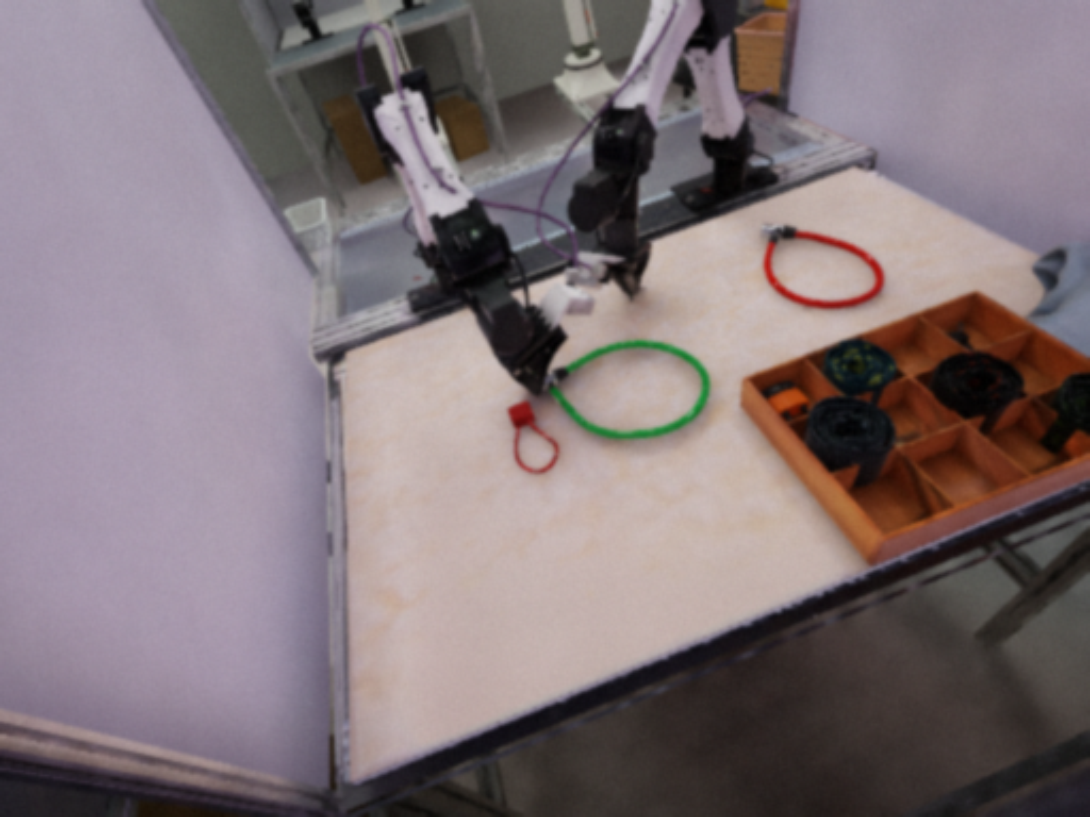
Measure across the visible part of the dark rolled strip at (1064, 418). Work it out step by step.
Physical span ≈ 7.3 cm
Edge pixels: (1064, 378), (1064, 444)
Apparent span = 444 - 378 = 66 px
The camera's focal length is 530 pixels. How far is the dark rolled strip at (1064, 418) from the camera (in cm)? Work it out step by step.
Depth = focal length * physical span / apparent span = 530 * 7.3 / 66 = 58.6 cm
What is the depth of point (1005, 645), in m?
1.275
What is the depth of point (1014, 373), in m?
0.615
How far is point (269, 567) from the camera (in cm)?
64.1
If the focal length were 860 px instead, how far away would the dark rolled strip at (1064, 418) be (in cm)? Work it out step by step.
Depth = focal length * physical span / apparent span = 860 * 7.3 / 66 = 95.1 cm
